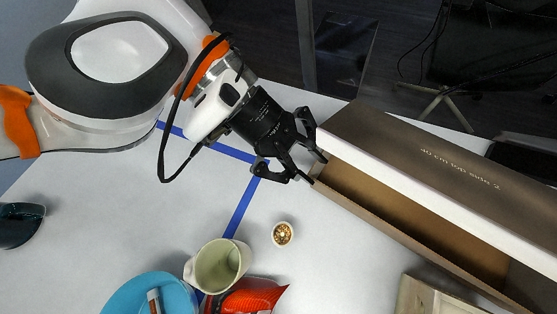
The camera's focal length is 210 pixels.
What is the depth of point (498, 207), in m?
0.260
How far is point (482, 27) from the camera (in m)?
0.953
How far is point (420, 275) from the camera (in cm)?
40.9
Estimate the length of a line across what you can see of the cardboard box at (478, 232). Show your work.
Real span ≈ 21.1 cm
Edges: (457, 280), (508, 167)
Apparent span = √((508 - 457)² + (280 - 167)²) = 124 px
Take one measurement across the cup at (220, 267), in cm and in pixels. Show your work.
Real span ≈ 8.5 cm
Edges: (201, 247), (235, 282)
Apparent span = √((235 - 201)² + (282 - 247)²) = 49 px
